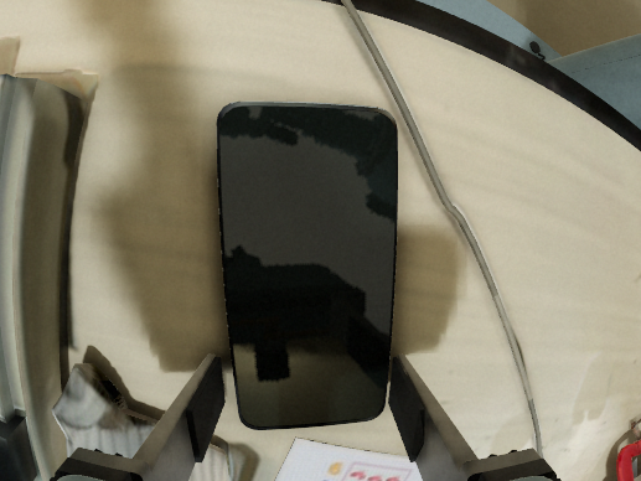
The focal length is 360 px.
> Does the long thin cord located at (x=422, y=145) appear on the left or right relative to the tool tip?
right
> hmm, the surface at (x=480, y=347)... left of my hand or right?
right
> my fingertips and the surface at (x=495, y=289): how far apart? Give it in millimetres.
122
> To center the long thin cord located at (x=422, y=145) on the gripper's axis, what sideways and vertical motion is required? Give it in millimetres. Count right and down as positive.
59, -121
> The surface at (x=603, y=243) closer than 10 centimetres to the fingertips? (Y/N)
N
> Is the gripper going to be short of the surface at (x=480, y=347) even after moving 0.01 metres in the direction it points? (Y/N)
Y
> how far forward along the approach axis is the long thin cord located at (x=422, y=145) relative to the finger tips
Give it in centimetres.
1.3
